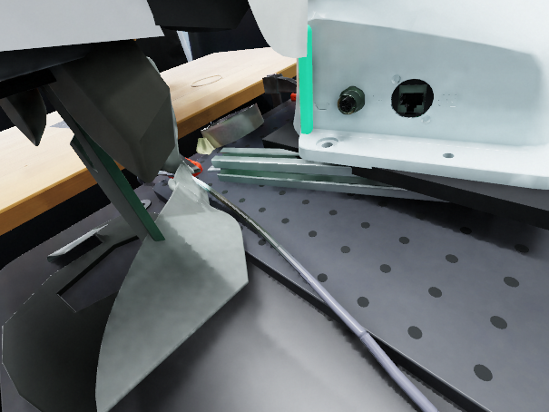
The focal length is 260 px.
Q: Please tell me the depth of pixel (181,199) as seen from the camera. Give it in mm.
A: 190
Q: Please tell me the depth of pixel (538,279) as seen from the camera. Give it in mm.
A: 127
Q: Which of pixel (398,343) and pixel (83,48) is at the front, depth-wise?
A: pixel (83,48)
